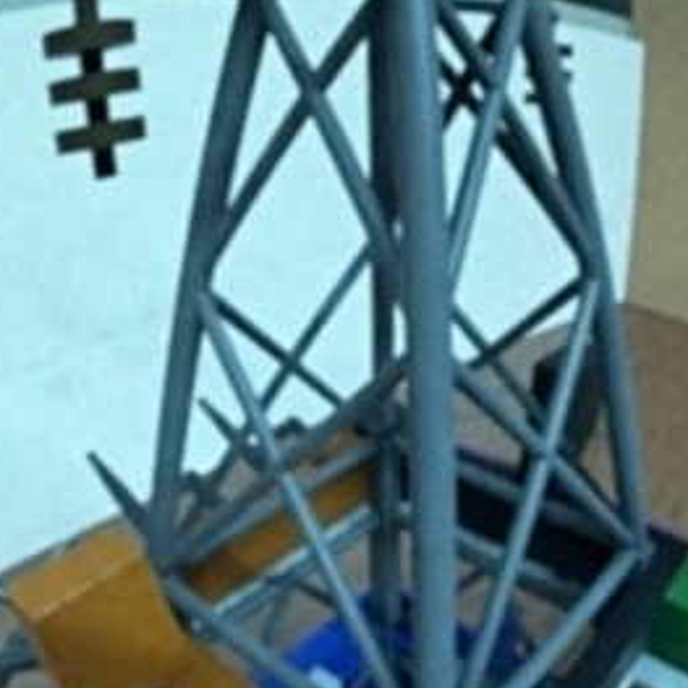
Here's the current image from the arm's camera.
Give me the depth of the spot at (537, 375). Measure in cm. Looks like 17.4 cm.
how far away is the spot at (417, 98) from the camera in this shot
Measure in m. Depth: 0.084 m.
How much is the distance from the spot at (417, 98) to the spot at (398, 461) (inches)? Best guess: 5.5 in.
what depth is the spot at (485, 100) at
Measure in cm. Somewhere near 9.8 cm.
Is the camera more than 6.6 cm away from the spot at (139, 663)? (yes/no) yes
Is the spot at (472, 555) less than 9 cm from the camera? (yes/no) no
